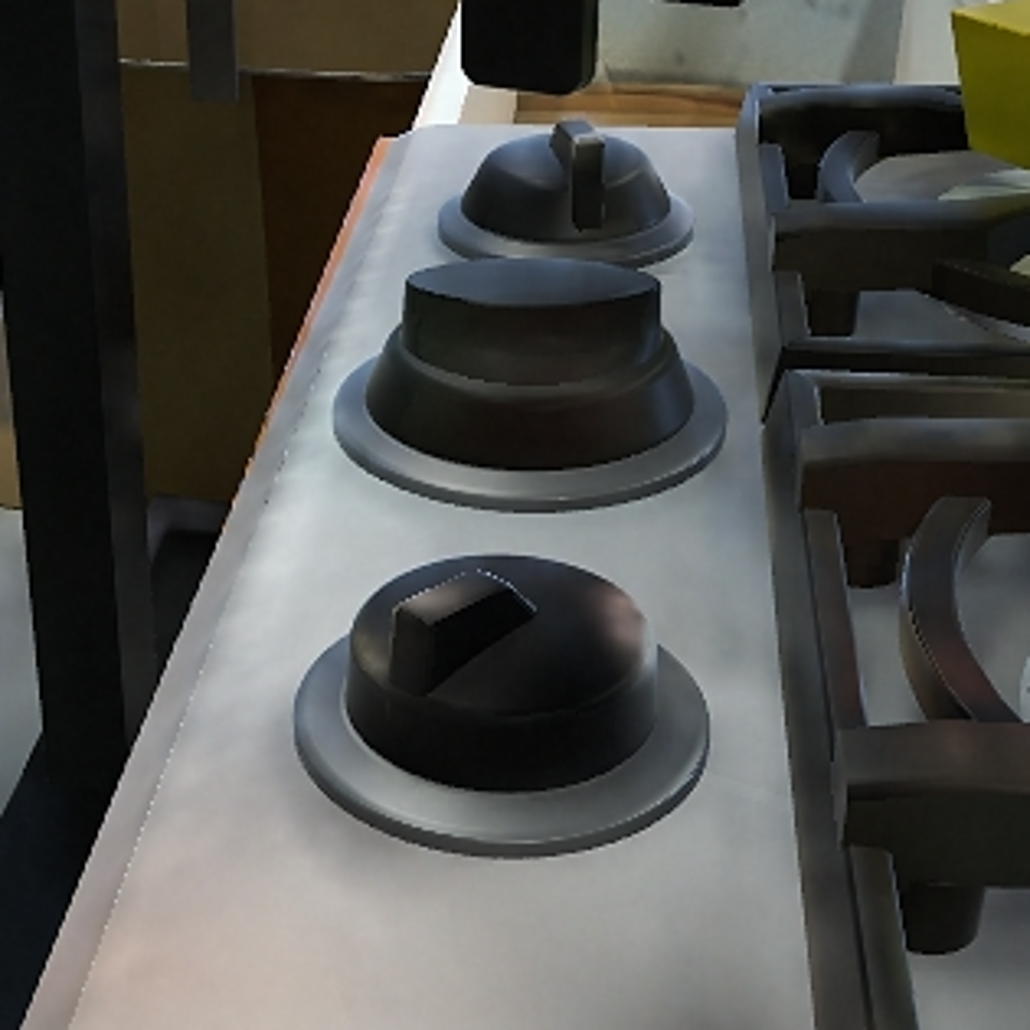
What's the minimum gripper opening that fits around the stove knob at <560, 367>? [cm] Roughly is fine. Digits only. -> 5
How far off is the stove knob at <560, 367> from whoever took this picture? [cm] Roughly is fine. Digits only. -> 27
